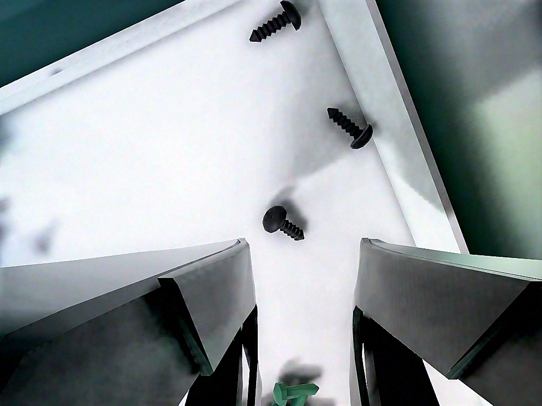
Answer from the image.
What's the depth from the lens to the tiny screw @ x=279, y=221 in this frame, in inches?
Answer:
4.4 inches
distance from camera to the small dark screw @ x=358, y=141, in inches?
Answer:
4.4 inches
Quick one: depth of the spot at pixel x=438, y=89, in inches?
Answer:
4.8 inches
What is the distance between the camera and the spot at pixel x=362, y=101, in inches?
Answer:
4.5 inches
